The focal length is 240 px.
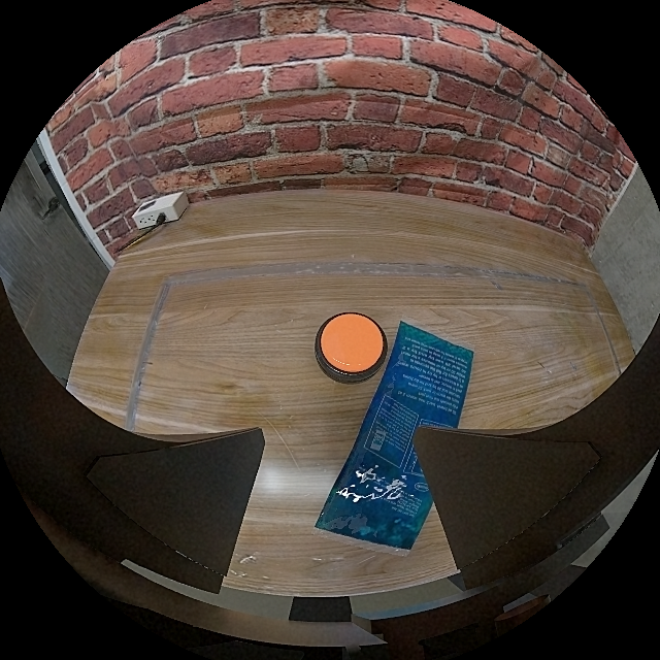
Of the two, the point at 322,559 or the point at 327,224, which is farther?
the point at 327,224

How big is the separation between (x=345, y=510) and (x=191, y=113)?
643mm

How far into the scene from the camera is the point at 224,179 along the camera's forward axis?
438 mm

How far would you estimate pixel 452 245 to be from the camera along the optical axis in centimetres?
42.1

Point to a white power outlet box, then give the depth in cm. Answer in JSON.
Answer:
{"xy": [162, 212], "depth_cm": 42.7}

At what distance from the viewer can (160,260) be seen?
0.39 meters

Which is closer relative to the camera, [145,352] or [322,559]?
[322,559]

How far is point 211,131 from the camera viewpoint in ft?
1.01

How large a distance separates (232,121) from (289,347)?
1.383 feet

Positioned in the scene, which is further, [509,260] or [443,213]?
[443,213]

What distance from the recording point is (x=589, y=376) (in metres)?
0.28

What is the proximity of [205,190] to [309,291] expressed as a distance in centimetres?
40.8

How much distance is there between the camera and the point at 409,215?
0.46 meters

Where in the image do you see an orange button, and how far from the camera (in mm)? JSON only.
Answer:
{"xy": [342, 354], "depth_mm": 268}

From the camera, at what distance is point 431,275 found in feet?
1.24

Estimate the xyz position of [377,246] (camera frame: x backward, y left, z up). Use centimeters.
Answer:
(-40.6, -8.5, 14.7)

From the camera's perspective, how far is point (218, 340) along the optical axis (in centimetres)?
31.3

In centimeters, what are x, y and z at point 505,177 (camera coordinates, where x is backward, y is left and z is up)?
(-45.7, -49.6, 43.0)

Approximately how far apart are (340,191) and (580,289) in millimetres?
702
